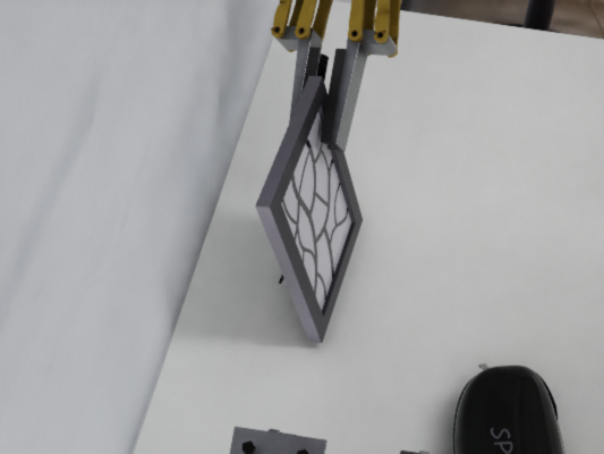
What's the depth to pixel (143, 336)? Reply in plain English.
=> Looks like 76.3 centimetres.
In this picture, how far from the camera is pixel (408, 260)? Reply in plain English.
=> Roughly 88.4 centimetres.
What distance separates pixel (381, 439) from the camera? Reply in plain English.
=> 78.8 centimetres from the camera.
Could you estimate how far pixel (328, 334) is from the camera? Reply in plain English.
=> The camera is 84.2 centimetres from pixel (328, 334).
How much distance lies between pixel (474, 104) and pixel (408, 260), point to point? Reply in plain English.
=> Around 18.1 centimetres, point to point.
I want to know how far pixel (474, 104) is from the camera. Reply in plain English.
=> Pixel (474, 104) sits about 98.9 centimetres away.
